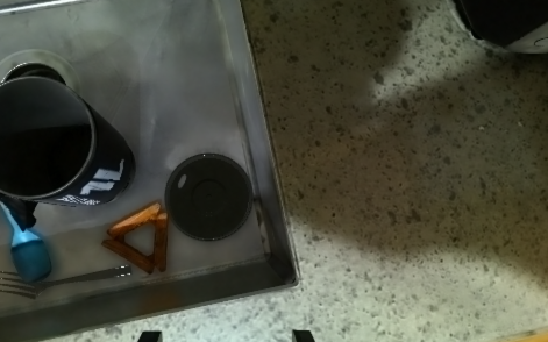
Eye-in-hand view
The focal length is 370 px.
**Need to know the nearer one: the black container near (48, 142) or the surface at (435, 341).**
The surface at (435, 341)

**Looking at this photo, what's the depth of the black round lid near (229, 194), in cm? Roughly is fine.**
47 centimeters

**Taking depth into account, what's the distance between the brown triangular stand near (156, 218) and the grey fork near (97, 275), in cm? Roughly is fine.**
10 centimeters

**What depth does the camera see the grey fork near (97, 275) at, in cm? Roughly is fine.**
43 centimeters

